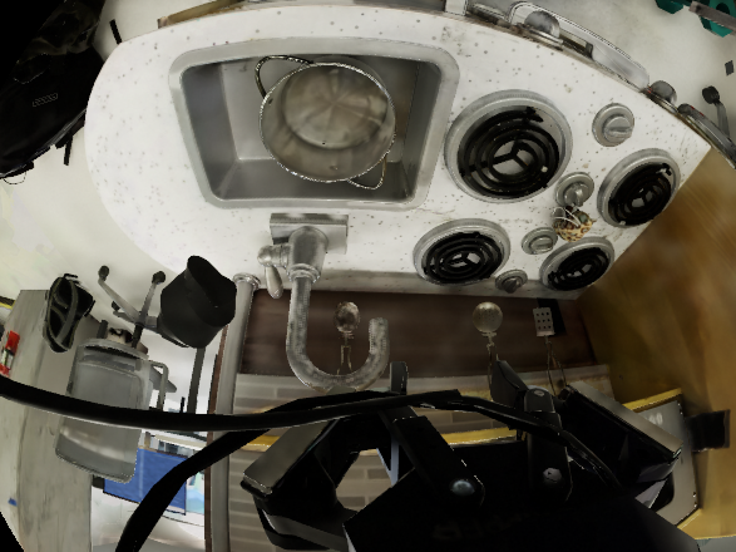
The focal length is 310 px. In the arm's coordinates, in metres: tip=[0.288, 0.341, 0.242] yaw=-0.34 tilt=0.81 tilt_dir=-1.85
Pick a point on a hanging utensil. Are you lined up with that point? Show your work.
Hanging utensil: pixel (489, 306)
Spot straight below the gripper: (413, 136)
Gap right in the image ≈ 0.112 m
Gap up in the image ≈ -0.201 m
Image right, in the arm's axes = (cos(yaw), sin(yaw)) = (cos(-0.34), sin(-0.34)) = (0.943, -0.333)
Image up, in the arm's axes = (-sin(yaw), cos(yaw)) = (0.333, 0.943)
Move = gap right × image right + gap up × image up = 0.112 × (0.943, -0.333) + (-0.201) × (0.333, 0.943) = (0.039, -0.227) m
Goal = tip + move = (0.288, 0.341) + (0.039, -0.227) = (0.327, 0.114) m
Length of the move = √(0.039² + (-0.227)²) = 0.230 m
Lined up (within 0.02 m)? 0.230 ≥ 0.02, so no
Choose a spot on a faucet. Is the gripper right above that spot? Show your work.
Faucet: pixel (378, 364)
Spot straight below the gripper: (413, 136)
Gap right in the image ≈ -0.043 m
Gap up in the image ≈ -0.110 m
Image right, in the arm's axes = (cos(yaw), sin(yaw)) = (cos(-0.34), sin(-0.34)) = (0.943, -0.333)
Image up, in the arm's axes = (-sin(yaw), cos(yaw)) = (0.333, 0.943)
Move = gap right × image right + gap up × image up = -0.043 × (0.943, -0.333) + (-0.110) × (0.333, 0.943) = (-0.077, -0.089) m
Goal = tip + move = (0.288, 0.341) + (-0.077, -0.089) = (0.211, 0.252) m
Length of the move = √((-0.077)² + (-0.089)²) = 0.118 m
Lined up (within 0.02 m)? 0.118 ≥ 0.02, so no
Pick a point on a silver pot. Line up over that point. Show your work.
Silver pot: pixel (302, 133)
Spot straight below the gripper: (413, 136)
Gap right in the image ≈ -0.122 m
Gap up in the image ≈ -0.002 m
Image right, in the arm's axes = (cos(yaw), sin(yaw)) = (cos(-0.34), sin(-0.34)) = (0.943, -0.333)
Image up, in the arm's axes = (-sin(yaw), cos(yaw)) = (0.333, 0.943)
Move = gap right × image right + gap up × image up = -0.122 × (0.943, -0.333) + (-0.002) × (0.333, 0.943) = (-0.116, 0.039) m
Goal = tip + move = (0.288, 0.341) + (-0.116, 0.039) = (0.172, 0.380) m
Length of the move = √((-0.116)² + 0.039²) = 0.122 m
Lined up to begin with (within 0.02 m)? 0.122 ≥ 0.02, so no
